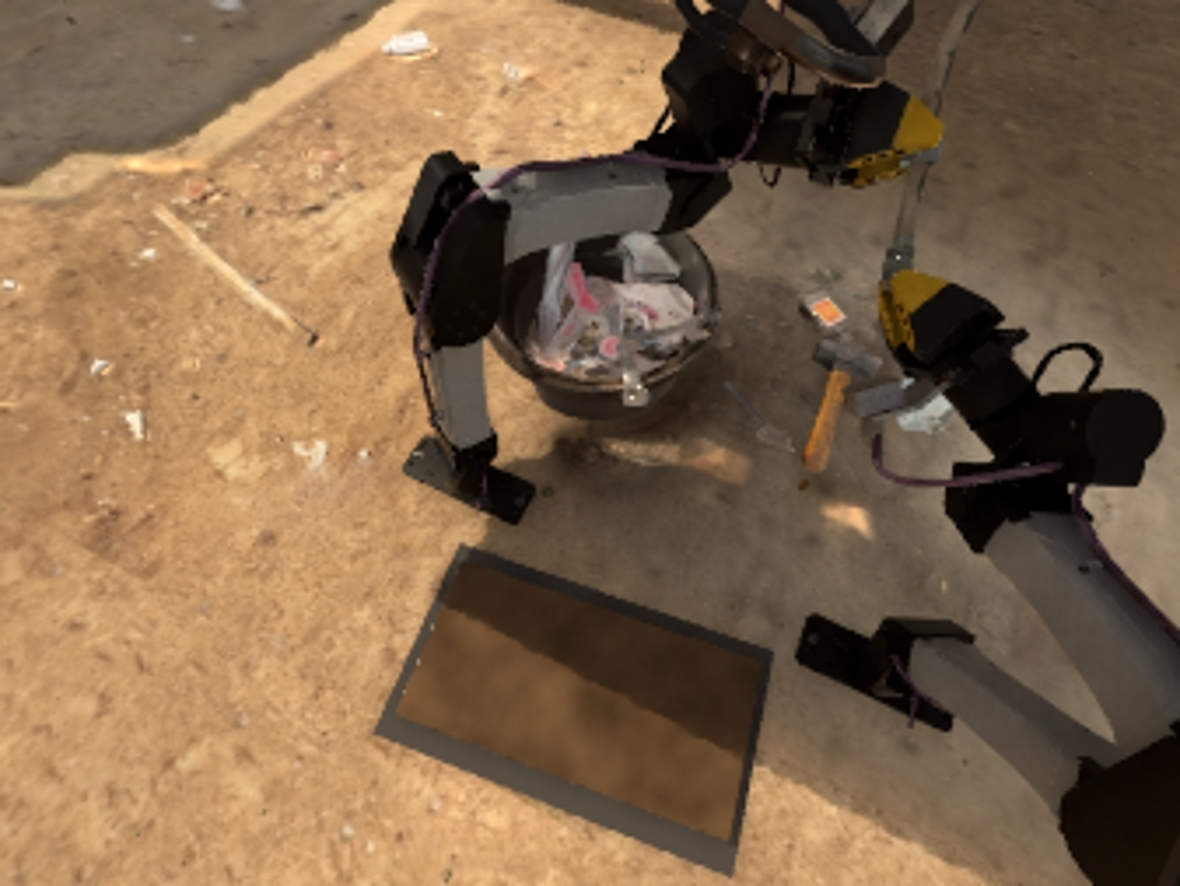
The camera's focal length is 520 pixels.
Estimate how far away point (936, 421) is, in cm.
80.7
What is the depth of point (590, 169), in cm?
45.4
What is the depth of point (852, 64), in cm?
33.8
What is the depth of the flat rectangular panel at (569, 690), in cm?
66.4
